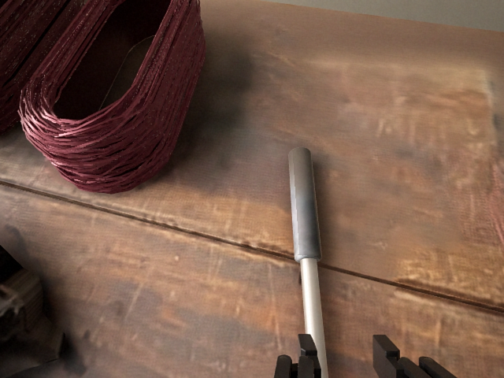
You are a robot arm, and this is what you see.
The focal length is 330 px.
Moving forward 22 centimetres along where it's aimed, does the hand stay short of the dark red wire coil @ (113, 150)? No
Looking at the image, how far left or right of the fingertips is the dark red wire coil @ (113, 150)? It comes to 17.0 centimetres left.
Where along the depth axis is the spot at pixel (68, 38), counting from the camera? 32.2 centimetres.
